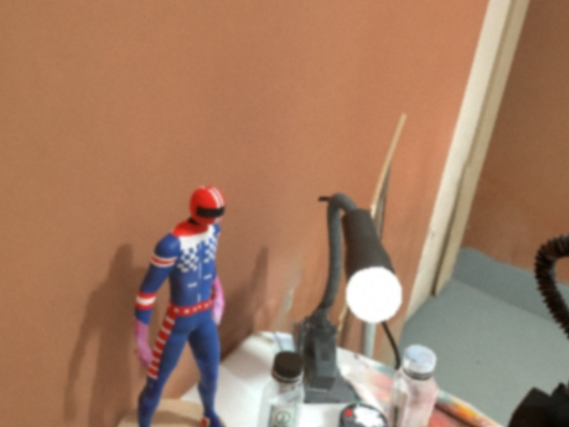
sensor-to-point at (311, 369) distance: 100.4 centimeters
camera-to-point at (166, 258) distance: 68.9 centimeters
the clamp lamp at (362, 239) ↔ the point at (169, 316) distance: 27.1 centimeters
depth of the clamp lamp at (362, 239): 89.0 centimeters
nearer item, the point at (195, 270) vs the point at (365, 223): The point at (195, 270)
